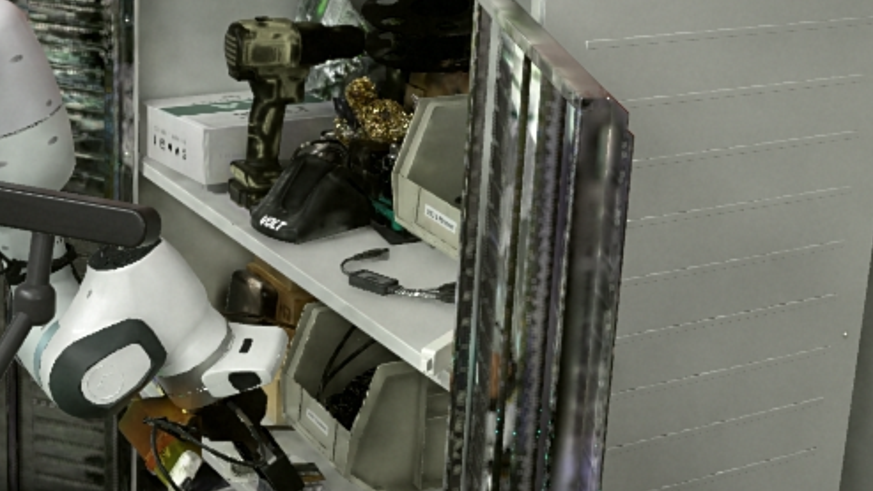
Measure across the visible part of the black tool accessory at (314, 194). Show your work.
Real size ~ 13.8 cm
Endpoints: (249, 212), (362, 182)
Apparent size = sqrt((362 - 249)**2 + (212 - 182)**2) = 117 px
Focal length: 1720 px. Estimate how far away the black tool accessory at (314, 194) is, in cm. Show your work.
Distance from the camera = focal length * real size / apparent size = 1720 * 13.8 / 117 = 202.9 cm
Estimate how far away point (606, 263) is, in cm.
111.8
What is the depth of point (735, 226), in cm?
162.4
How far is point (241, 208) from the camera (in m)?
2.098
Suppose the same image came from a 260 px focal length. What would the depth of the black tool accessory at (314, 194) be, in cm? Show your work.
Distance from the camera = focal length * real size / apparent size = 260 * 13.8 / 117 = 30.7 cm
